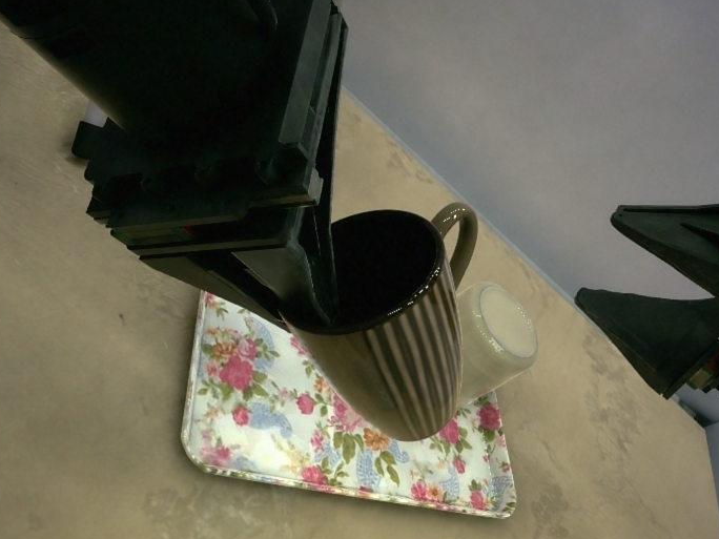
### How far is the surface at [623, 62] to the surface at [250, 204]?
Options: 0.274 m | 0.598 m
0.598 m

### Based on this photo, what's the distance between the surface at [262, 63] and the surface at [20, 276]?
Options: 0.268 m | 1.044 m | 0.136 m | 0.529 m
0.268 m

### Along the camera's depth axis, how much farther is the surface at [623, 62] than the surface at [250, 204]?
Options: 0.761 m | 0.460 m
0.460 m

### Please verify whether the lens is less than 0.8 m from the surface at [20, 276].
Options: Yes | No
Yes

